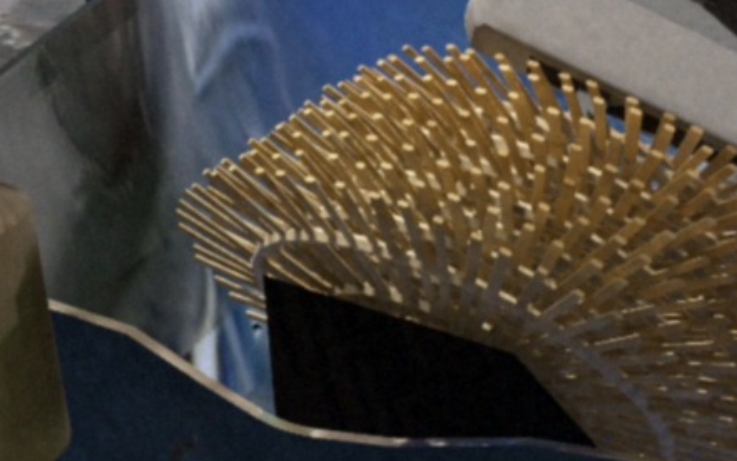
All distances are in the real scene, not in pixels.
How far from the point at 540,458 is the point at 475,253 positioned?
112 millimetres

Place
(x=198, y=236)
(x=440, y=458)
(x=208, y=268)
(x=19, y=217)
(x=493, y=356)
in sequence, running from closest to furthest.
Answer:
(x=19, y=217) < (x=440, y=458) < (x=493, y=356) < (x=198, y=236) < (x=208, y=268)

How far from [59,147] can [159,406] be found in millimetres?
233

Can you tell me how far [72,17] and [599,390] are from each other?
340mm

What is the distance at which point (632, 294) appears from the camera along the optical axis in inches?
63.39

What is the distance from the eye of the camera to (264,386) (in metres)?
1.81

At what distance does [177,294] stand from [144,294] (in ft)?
0.06

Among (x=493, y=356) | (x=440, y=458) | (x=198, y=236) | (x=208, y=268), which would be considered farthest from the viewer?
(x=208, y=268)

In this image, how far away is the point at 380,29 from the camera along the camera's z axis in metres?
1.97

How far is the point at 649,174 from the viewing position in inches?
63.94

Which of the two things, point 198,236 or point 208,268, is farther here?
point 208,268

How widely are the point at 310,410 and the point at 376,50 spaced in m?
0.34

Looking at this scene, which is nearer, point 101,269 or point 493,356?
point 493,356

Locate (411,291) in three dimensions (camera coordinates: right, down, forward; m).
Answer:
(0.017, 0.024, 1.621)

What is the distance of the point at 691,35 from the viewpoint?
176.3 cm

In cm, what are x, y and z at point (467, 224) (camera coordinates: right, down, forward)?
(3.9, -0.2, 162.1)

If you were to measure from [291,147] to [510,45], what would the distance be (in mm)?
119

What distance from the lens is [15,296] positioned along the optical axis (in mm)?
1406

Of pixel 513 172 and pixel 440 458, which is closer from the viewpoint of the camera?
pixel 440 458

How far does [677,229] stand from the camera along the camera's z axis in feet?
5.54

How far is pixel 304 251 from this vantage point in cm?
164.7

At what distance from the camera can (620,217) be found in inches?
64.20

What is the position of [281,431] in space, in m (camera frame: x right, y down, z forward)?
(-0.032, 0.075, 1.542)
